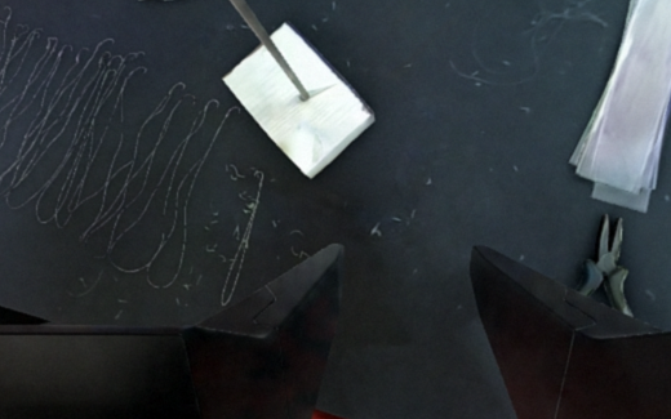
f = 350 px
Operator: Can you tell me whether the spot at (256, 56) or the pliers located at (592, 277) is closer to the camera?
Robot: the pliers located at (592, 277)
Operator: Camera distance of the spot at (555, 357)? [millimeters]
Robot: 59 millimetres
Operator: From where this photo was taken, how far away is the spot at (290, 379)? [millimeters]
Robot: 68 millimetres
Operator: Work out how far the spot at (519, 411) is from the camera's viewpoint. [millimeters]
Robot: 74 millimetres
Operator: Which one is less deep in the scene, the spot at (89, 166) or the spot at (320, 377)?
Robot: the spot at (320, 377)
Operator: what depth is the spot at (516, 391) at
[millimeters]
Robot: 75 millimetres
